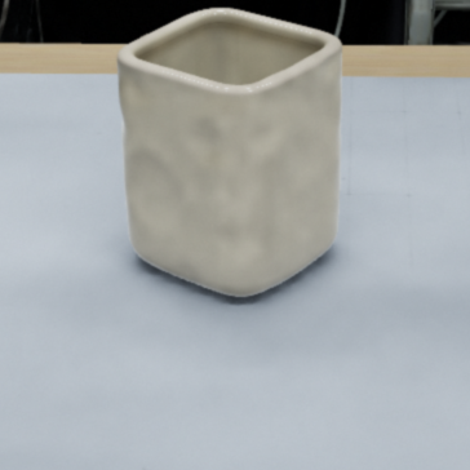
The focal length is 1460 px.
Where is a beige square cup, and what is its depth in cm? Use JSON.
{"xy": [274, 137], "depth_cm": 61.7}
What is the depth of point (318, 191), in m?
0.65
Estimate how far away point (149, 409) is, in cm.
58.7
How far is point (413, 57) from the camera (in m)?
0.94
